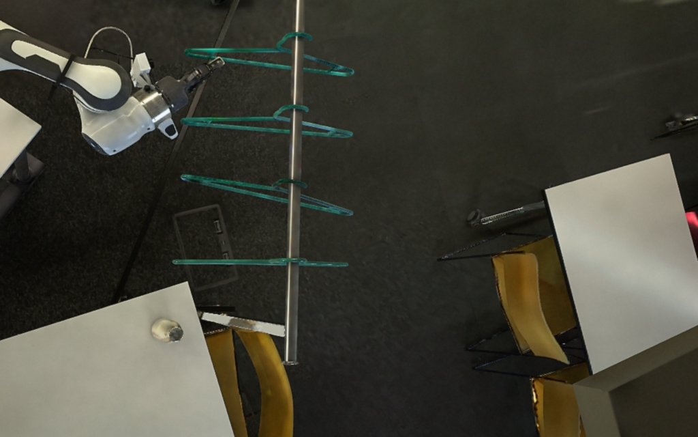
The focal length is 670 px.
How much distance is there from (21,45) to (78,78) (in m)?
0.116

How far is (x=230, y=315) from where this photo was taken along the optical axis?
5.966ft

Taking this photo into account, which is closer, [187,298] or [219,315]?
[219,315]

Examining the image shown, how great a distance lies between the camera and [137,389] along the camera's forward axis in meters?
2.044

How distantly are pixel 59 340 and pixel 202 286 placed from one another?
3.073 ft

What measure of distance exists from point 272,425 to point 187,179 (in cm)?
112.8

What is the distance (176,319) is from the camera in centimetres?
211.0

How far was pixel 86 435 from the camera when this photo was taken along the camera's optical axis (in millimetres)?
1976

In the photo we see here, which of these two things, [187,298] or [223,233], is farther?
[223,233]

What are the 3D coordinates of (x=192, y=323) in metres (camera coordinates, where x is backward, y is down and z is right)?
(-2.129, 0.332, -0.496)

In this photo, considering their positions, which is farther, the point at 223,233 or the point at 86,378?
the point at 223,233

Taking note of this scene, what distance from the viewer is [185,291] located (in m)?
2.130

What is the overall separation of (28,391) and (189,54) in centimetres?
110.0

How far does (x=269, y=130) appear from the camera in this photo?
63.29 inches

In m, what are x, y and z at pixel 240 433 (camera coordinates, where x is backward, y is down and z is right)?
(-2.479, 0.791, -0.398)

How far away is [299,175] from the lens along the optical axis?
1.398 meters

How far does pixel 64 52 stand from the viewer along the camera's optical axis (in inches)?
51.90

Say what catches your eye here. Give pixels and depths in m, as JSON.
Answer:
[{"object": "metal clothes rack", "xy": [293, 279], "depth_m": 1.370}, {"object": "green hanger", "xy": [301, 34], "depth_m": 1.416}]
